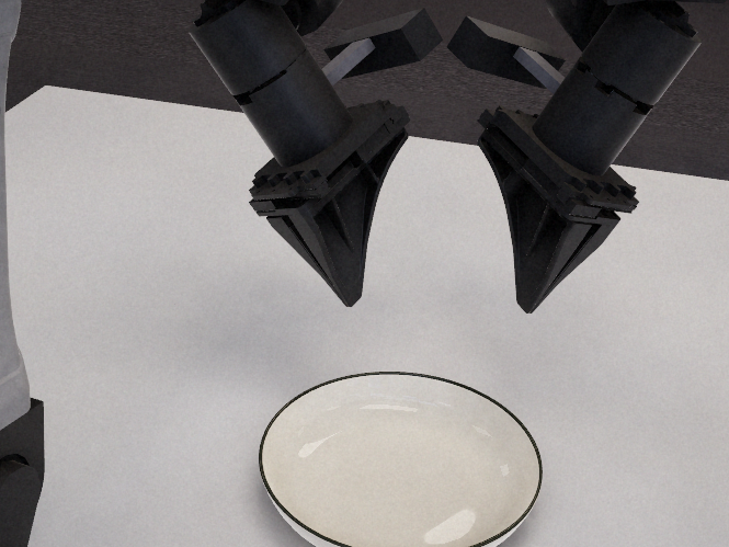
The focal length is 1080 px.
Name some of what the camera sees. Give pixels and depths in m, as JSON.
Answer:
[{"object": "white plate", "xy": [335, 477], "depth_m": 0.706}]

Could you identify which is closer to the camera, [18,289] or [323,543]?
[323,543]

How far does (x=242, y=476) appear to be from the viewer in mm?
719

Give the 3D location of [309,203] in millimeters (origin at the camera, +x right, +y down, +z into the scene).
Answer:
(-34, -44, 676)

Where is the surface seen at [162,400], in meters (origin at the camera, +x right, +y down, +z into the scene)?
(-0.146, 0.092, 0.786)

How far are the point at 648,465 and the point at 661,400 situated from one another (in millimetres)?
80

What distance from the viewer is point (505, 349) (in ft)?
2.834

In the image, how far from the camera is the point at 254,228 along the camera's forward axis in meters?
1.020

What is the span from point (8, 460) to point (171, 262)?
1.553 ft

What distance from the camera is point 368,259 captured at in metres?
0.980

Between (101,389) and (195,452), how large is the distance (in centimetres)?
10.2

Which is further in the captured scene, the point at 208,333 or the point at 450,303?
the point at 450,303

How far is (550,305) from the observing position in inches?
36.42

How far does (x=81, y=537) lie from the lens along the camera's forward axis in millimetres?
665

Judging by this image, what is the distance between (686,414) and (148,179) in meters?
0.585

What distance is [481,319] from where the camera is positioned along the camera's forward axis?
0.900 m

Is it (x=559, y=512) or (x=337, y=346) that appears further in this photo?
(x=337, y=346)

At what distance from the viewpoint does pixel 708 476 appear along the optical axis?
2.428ft
